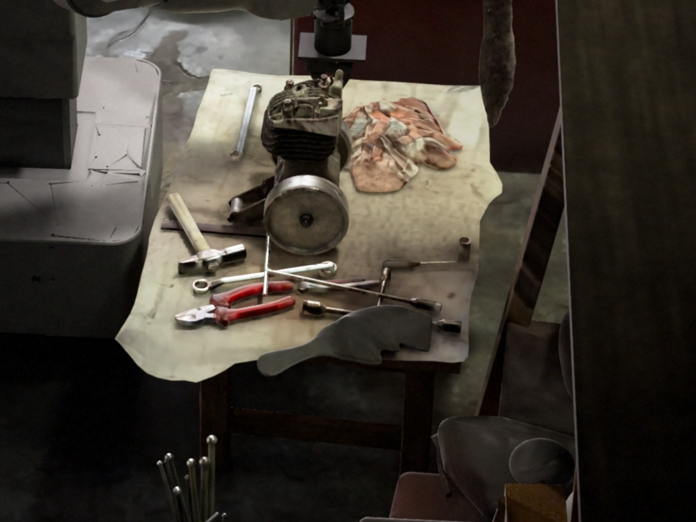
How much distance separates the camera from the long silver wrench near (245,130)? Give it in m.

4.76 meters.

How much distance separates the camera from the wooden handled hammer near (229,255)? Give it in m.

4.50 meters.

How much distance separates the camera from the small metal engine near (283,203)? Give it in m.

4.48 meters.

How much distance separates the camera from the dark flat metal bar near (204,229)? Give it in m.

4.57 meters.

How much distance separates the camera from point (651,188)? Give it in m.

3.33 meters.

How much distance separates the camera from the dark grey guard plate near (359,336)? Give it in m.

4.35 meters.

